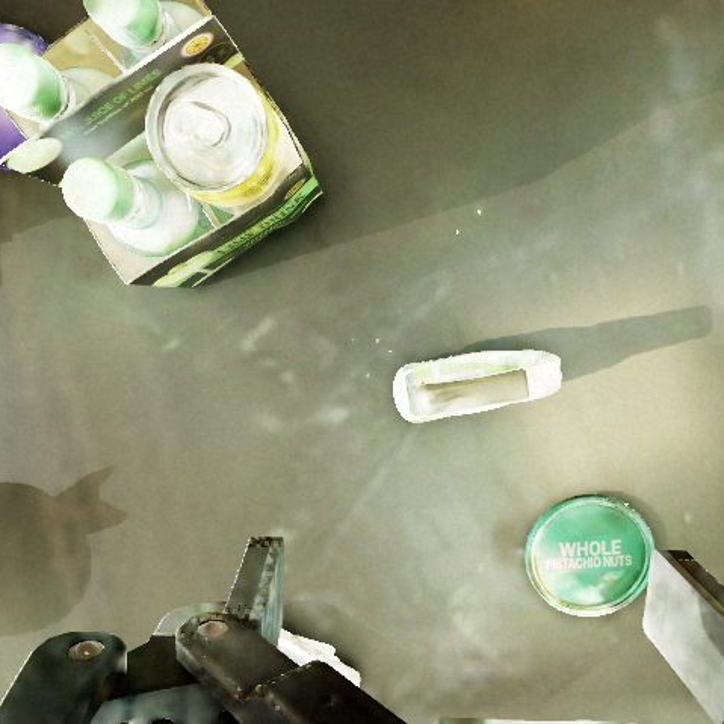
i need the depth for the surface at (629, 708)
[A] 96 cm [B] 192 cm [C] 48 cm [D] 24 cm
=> [C]
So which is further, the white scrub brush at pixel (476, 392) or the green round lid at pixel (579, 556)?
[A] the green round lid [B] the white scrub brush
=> [A]
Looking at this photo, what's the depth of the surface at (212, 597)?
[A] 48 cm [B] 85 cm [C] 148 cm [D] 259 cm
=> [A]
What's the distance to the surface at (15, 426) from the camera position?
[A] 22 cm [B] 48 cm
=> [B]
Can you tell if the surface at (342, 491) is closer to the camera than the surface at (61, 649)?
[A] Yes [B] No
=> [B]
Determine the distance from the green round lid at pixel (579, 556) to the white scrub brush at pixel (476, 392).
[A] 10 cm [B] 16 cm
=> [B]
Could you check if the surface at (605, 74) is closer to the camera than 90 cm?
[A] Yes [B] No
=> [A]
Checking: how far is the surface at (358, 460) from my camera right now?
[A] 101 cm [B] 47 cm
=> [B]
